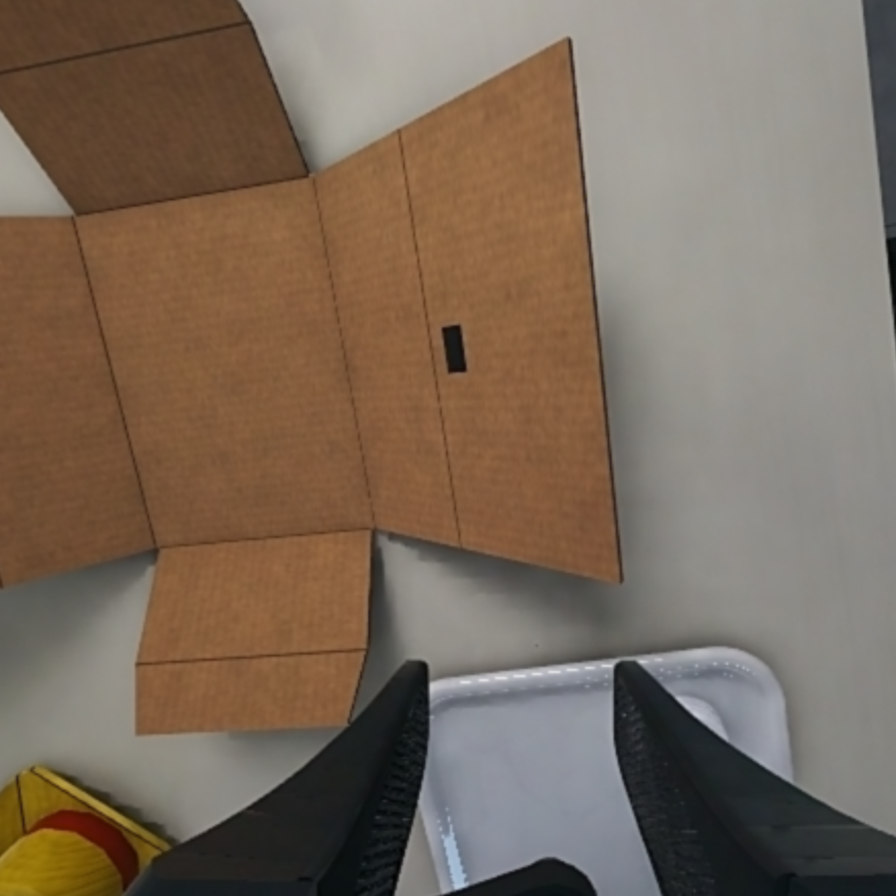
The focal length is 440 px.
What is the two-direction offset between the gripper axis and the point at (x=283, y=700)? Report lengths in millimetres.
The sideways and vertical offset from the gripper's axis to the point at (x=283, y=700) is 107 mm to the left and 63 mm down.
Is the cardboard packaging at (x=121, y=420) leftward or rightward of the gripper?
Confirmed: left.
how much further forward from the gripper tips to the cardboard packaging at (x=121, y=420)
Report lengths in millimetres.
Around 115 mm to go.
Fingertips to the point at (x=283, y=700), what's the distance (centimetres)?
approx 15.3 cm
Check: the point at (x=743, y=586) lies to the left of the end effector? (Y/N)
N
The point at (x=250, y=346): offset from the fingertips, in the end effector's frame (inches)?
Move 5.1 in to the left, 4.1 in up and 4.1 in forward.
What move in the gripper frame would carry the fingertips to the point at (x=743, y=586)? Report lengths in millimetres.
The fingertips will meet the point at (x=743, y=586) after a gripper-frame move of 117 mm to the right, 18 mm down and 107 mm forward.
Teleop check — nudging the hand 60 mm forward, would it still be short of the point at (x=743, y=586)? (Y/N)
Y
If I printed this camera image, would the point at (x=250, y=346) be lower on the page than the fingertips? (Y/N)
N.
